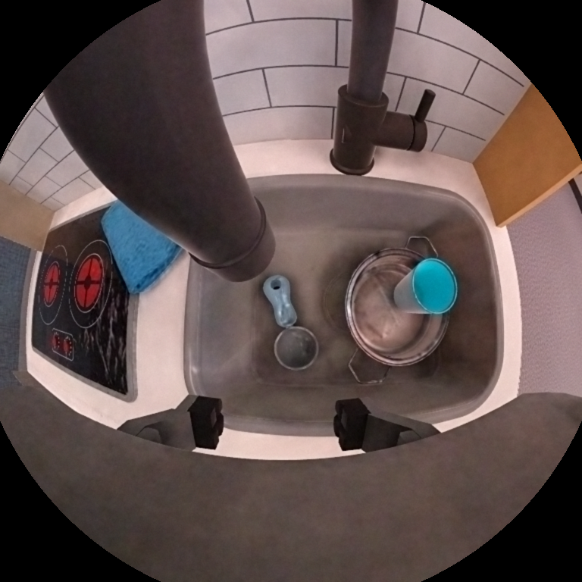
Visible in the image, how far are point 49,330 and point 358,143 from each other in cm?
38.4

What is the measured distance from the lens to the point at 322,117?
135 mm

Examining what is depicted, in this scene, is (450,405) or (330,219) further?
(330,219)

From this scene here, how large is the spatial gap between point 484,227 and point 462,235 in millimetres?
25

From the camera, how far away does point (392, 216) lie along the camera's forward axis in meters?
0.175

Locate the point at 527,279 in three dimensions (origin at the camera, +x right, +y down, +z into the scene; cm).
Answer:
(127.3, -6.3, 68.8)

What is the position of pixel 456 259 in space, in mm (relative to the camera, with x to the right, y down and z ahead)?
(154, -29, 162)

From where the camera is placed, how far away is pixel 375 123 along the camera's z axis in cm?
9.9

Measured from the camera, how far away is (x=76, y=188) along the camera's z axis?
0.170 meters

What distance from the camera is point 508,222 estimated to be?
120 mm

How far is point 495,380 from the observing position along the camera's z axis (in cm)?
10.7

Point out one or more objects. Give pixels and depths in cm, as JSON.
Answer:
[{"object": "metal pot", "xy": [386, 323], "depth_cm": 19.0}, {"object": "blue plastic cup", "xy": [419, 294], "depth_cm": 18.6}, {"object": "tap lever", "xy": [421, 131], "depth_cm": 10.1}]

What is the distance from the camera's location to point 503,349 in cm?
11.0

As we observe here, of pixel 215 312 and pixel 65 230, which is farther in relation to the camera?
pixel 65 230

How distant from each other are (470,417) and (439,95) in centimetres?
24.5

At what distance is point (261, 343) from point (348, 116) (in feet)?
0.631

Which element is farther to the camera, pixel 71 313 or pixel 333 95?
pixel 71 313

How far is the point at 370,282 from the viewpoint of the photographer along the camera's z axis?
198 mm
